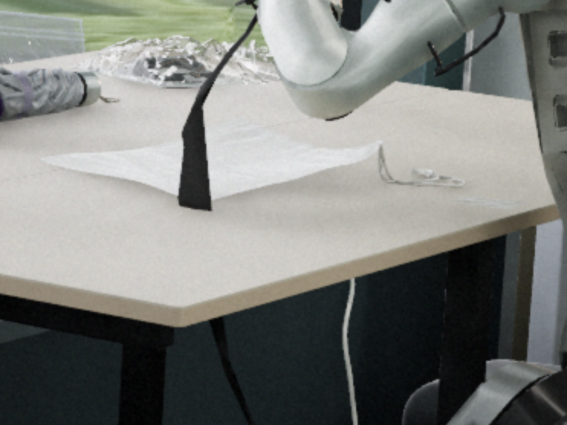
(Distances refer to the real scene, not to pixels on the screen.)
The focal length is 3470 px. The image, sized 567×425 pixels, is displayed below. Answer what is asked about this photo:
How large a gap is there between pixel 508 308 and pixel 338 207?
6.814 feet

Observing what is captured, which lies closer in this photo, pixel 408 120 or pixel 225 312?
pixel 225 312

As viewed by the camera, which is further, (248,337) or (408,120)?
(248,337)

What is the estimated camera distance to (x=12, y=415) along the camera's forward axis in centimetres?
406.6

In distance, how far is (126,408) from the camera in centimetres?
392.4

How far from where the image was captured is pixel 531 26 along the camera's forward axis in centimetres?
292.1

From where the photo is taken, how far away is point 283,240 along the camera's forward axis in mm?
2850

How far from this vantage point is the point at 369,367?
4.768m

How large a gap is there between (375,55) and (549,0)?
15.7 cm

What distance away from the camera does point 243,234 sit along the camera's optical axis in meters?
2.865

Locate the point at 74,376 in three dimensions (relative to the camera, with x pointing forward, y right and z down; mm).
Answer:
(4162, -251, 197)

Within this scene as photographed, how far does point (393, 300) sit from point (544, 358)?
10.03 inches

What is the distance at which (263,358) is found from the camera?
4.527 metres

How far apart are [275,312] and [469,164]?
1284mm

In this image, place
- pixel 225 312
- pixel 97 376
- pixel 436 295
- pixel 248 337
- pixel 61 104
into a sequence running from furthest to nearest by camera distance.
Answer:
pixel 436 295, pixel 248 337, pixel 97 376, pixel 61 104, pixel 225 312

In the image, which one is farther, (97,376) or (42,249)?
(97,376)

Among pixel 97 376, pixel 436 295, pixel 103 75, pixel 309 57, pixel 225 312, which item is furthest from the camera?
pixel 436 295

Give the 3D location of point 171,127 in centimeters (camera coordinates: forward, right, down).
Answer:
(338.3, -10.9, -8.3)

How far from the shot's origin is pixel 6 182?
303.4 centimetres

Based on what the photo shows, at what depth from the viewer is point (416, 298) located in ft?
15.921

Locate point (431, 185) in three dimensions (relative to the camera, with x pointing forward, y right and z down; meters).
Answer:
(3.142, 0.134, -0.024)

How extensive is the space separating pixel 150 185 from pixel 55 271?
40.0 cm

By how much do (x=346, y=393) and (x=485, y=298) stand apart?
3.458 feet
